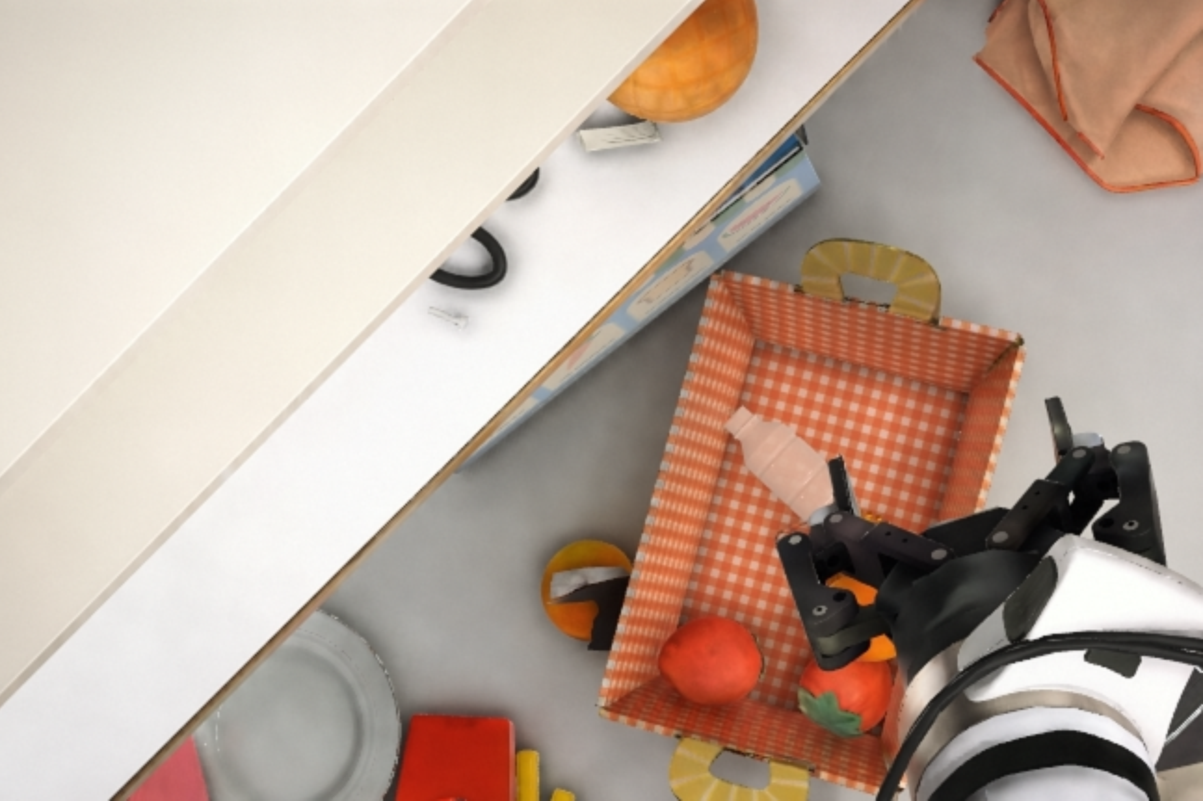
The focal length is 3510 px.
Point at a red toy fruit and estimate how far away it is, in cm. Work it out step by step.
Position in the image: (703, 660)
Edges: (658, 661), (763, 661)
Size in the image = 763 - 658 = 105 px
Physical size: about 6.1 cm
Distance = focal length * physical size / size in the image = 3510 * 6.1 / 105 = 203.9 cm
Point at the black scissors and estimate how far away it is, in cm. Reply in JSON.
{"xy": [491, 244], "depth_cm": 159.2}
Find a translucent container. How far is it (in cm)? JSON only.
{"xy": [785, 463], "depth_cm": 205.2}
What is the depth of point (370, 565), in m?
2.130
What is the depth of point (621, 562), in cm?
207.8
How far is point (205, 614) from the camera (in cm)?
161.5
